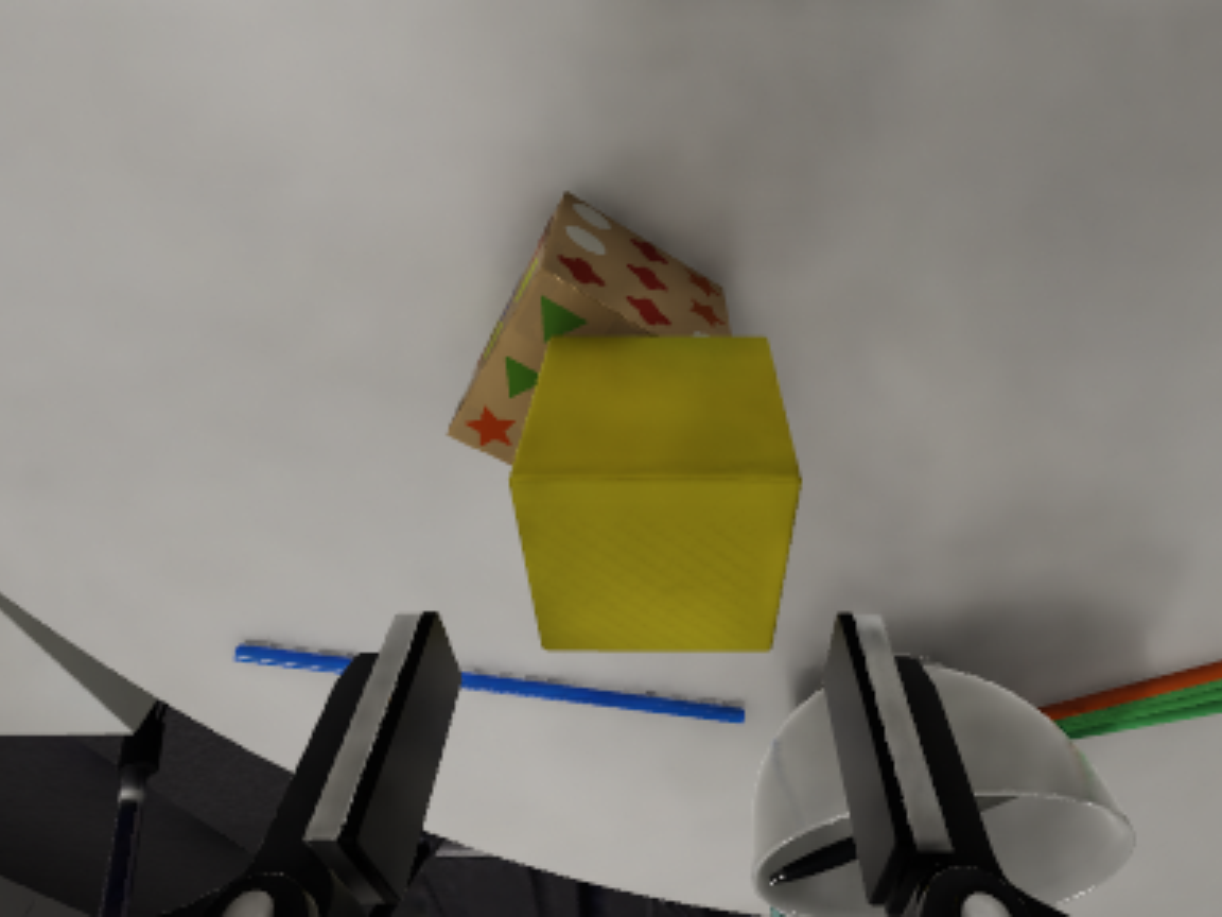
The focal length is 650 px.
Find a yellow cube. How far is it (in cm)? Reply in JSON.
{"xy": [650, 447], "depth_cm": 11.5}
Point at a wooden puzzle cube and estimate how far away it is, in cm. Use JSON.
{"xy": [628, 291], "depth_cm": 15.5}
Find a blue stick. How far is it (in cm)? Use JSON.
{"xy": [564, 692], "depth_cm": 32.6}
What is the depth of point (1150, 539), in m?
0.27
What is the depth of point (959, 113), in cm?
16.7
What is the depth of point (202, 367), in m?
0.21
